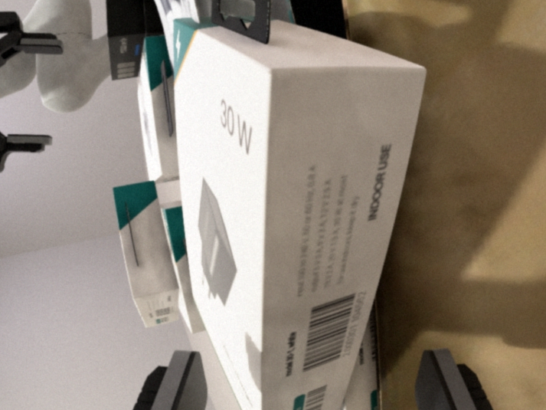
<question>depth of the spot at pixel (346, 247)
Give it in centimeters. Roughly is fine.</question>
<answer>10</answer>
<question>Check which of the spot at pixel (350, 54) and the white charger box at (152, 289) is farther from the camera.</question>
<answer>white charger box at (152, 289)</answer>
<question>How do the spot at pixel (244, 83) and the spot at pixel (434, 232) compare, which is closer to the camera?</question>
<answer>spot at pixel (244, 83)</answer>
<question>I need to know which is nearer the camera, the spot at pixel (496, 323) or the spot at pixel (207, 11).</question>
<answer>spot at pixel (496, 323)</answer>
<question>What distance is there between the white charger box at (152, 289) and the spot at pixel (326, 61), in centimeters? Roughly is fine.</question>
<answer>26</answer>
